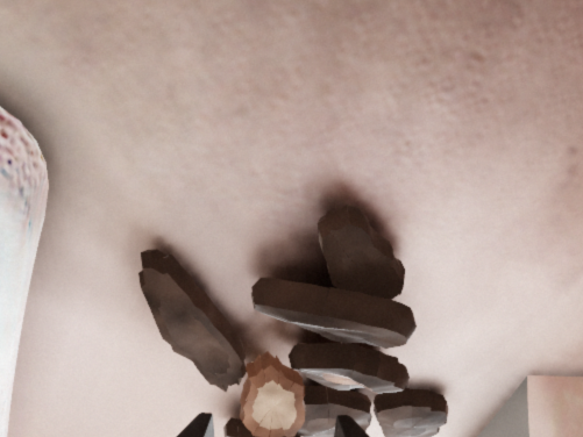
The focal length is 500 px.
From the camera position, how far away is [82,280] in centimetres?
9.9

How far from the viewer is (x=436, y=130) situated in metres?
0.078

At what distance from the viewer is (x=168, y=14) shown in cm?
6.5

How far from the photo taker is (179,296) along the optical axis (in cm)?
9.2

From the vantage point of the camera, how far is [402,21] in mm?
66

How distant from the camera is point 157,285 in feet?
0.295

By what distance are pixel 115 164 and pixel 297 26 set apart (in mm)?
38

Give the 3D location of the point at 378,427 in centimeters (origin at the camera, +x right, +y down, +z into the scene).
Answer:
(2.7, 6.4, 14.3)

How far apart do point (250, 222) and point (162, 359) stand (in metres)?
0.051

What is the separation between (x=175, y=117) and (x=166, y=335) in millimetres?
46

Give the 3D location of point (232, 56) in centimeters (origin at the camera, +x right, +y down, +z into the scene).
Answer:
(-0.8, -2.4, 7.0)

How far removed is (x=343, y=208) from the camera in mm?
84

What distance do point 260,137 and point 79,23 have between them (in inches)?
1.30

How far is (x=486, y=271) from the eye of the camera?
0.324ft

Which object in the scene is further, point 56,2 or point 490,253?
point 490,253

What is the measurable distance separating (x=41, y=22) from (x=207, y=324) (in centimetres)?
6.4

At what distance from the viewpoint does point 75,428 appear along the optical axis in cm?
14.5

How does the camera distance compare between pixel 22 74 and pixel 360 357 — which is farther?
pixel 360 357

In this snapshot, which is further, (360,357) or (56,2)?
(360,357)

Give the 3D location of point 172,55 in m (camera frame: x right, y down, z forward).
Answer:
(-0.017, -0.024, 0.069)

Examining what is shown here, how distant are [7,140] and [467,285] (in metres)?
0.092
